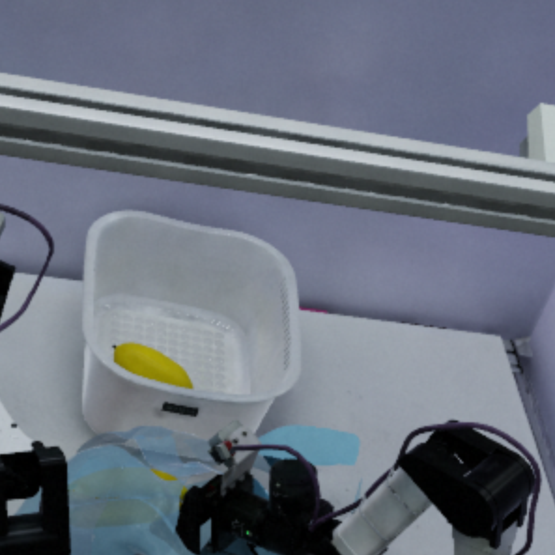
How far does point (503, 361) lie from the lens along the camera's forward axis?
9.305 feet

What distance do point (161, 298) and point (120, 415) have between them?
30.6cm

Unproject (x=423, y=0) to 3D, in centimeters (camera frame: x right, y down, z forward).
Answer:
(19.0, -36.0, 247.8)

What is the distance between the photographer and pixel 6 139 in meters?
1.25

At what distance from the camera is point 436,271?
279.7 cm

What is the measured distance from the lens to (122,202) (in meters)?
2.63

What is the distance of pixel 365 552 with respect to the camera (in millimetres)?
2157

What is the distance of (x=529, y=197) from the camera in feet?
4.42

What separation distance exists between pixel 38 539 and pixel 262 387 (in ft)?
2.61

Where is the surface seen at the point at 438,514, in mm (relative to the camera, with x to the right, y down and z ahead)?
(217, 320, 2539)

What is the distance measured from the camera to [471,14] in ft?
8.21

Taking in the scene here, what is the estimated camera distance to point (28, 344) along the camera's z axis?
2571 millimetres

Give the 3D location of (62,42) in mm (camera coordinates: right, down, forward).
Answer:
(-275, -301, 2444)

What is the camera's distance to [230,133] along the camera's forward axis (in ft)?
4.22
